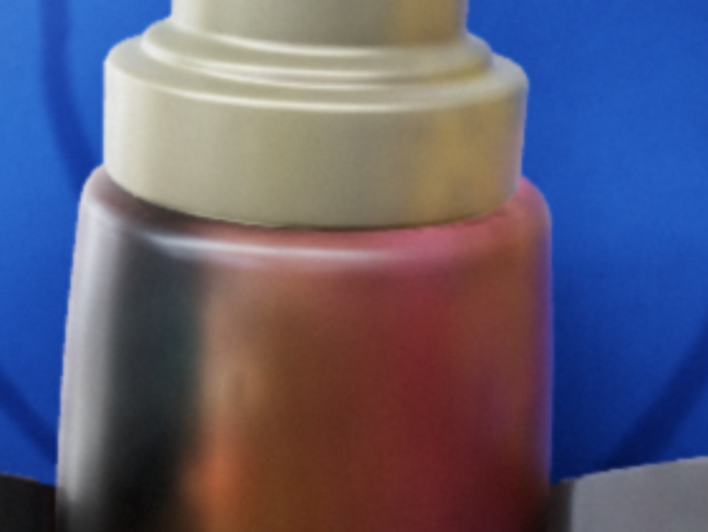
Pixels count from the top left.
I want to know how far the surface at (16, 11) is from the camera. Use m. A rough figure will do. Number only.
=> 0.17
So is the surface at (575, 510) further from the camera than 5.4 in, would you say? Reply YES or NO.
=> NO
